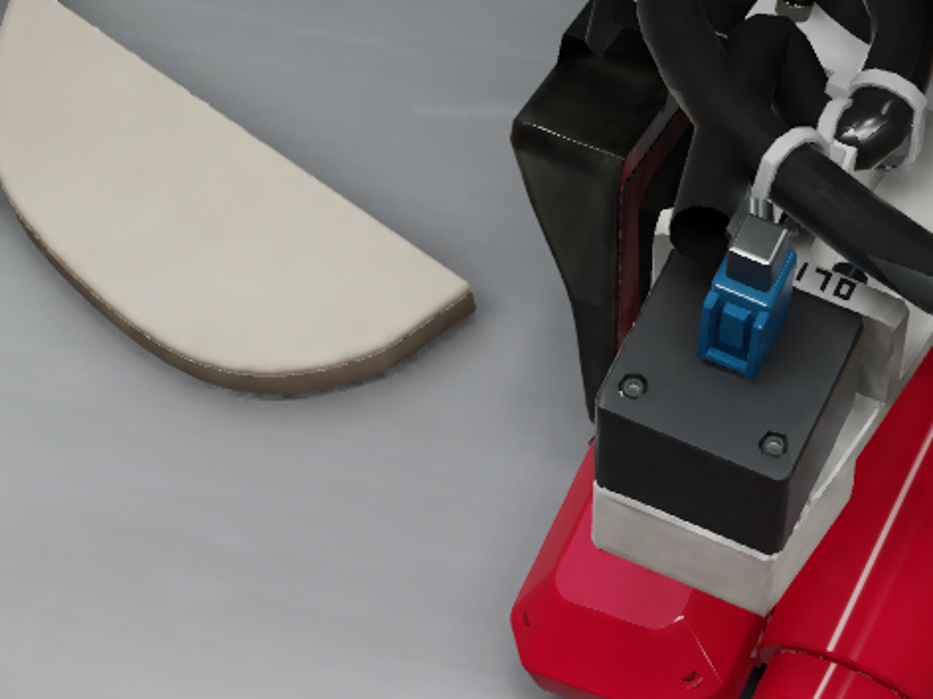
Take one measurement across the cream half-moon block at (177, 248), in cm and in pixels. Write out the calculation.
Physical size ≈ 4.2 cm
Opposite edges: (121, 331), (255, 136)
Size in the image = √((255 − 121)² + (331 − 136)²) = 237 px
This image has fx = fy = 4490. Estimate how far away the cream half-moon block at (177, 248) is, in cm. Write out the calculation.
Depth = focal length × physical size / size in the image = 4490 × 4.2 / 237 = 79.6 cm
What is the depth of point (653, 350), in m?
0.62
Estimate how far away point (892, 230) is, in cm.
60.6
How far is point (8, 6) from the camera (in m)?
0.81
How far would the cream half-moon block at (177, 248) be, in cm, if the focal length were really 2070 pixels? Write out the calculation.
Depth = focal length × physical size / size in the image = 2070 × 4.2 / 237 = 36.7 cm
